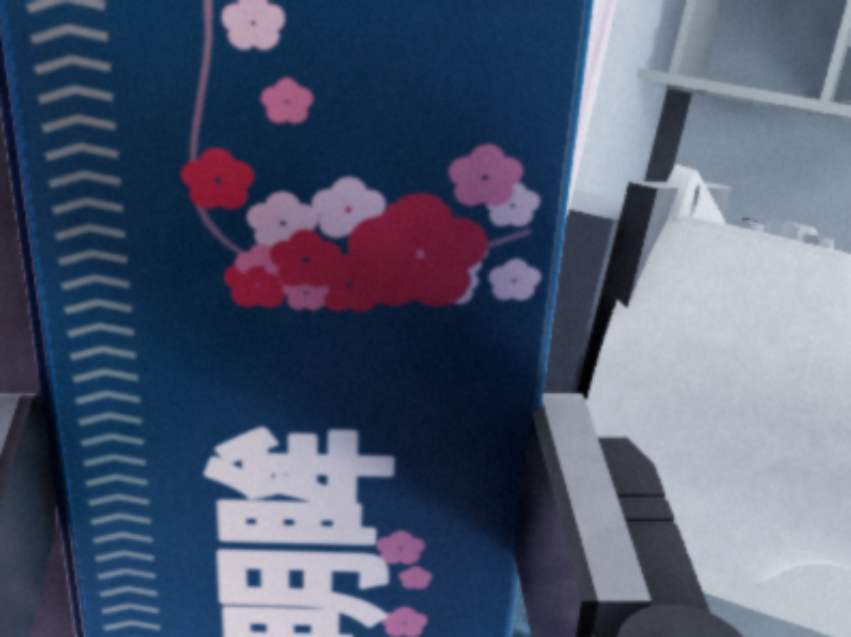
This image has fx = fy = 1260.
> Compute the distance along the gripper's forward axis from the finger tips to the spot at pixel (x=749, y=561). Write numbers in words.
two hundred seventy-nine millimetres
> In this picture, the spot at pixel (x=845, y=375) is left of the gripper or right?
right
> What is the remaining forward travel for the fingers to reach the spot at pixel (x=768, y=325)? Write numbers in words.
three hundred five millimetres
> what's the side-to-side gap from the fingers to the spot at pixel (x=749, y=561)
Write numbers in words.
right by one hundred ninety-three millimetres
